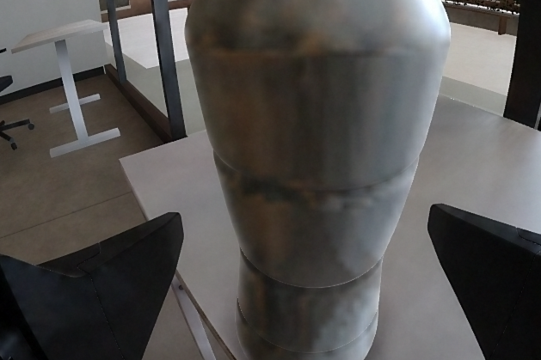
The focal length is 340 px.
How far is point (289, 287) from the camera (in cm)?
9.1
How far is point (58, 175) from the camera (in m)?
1.65
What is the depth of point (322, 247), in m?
0.08
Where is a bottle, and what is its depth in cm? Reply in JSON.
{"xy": [290, 51], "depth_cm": 5.3}
